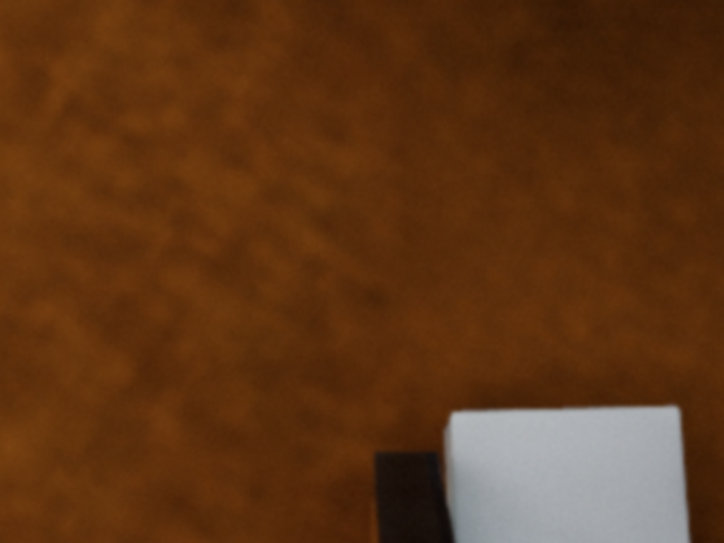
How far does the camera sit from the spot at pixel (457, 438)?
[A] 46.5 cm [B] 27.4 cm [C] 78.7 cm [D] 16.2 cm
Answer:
[D]
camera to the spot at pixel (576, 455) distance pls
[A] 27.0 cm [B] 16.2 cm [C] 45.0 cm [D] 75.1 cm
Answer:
[B]
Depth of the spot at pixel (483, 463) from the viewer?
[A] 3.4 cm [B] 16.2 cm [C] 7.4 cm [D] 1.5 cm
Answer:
[B]
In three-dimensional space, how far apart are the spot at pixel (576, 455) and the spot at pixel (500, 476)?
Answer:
0.8 cm
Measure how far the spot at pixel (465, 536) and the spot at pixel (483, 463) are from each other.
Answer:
0.8 cm
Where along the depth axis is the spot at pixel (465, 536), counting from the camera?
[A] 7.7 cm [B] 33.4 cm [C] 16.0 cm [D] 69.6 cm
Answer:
[C]
